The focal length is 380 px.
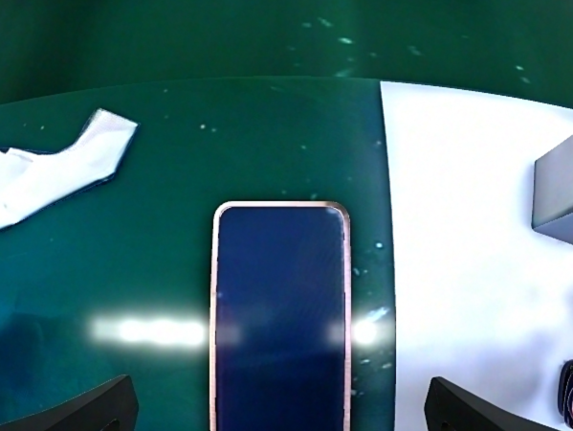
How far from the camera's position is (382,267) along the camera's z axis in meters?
0.22

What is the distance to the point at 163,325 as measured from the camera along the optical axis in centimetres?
21.1

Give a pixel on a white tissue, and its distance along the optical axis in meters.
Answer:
[53,180], 0.232 meters

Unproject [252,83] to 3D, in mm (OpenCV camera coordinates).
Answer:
(-24, -91, 251)

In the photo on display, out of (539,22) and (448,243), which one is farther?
(539,22)

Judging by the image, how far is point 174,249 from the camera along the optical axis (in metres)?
0.22

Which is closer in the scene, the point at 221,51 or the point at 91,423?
the point at 91,423

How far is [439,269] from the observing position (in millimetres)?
214

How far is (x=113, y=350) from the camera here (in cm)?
20.7

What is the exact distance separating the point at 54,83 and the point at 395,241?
0.956 feet

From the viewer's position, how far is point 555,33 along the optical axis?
0.27m

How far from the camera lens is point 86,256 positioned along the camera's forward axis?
22.3 cm

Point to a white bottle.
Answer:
(569, 178)

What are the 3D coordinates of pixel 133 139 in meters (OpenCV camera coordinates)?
(-0.105, -0.053, 0.242)

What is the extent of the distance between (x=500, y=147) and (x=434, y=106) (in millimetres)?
55

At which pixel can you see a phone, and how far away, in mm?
(274, 320), 201 mm

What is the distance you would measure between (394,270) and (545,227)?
0.11 m

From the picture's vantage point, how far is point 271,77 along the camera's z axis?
252mm

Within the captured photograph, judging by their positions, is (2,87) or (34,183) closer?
(34,183)

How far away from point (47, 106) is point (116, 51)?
0.234 feet
